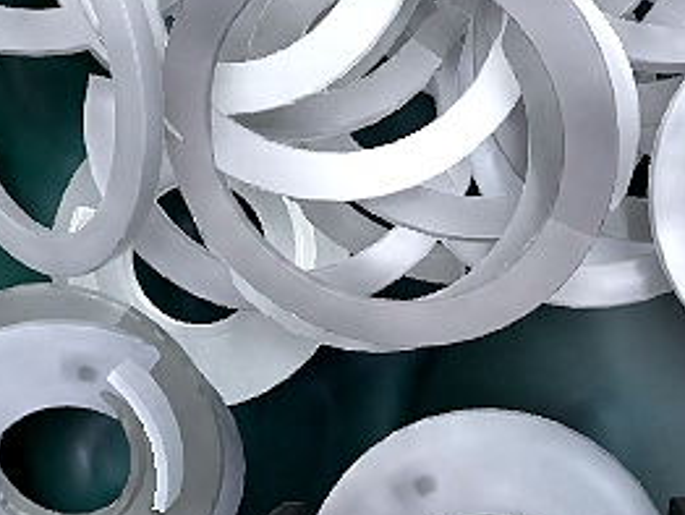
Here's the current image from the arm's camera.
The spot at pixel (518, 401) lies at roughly 120mm from the camera.
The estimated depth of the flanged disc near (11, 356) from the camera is 114mm.
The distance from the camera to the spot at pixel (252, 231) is 99mm.
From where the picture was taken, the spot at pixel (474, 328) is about 95mm away.
